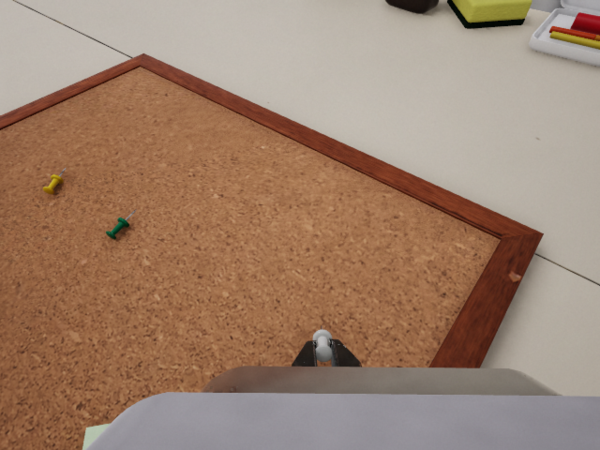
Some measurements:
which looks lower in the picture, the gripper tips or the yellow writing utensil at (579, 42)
the gripper tips

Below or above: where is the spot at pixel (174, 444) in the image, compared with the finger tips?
below

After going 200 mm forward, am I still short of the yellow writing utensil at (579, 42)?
yes

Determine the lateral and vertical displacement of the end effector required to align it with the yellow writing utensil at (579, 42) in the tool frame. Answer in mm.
287 mm right, 95 mm up

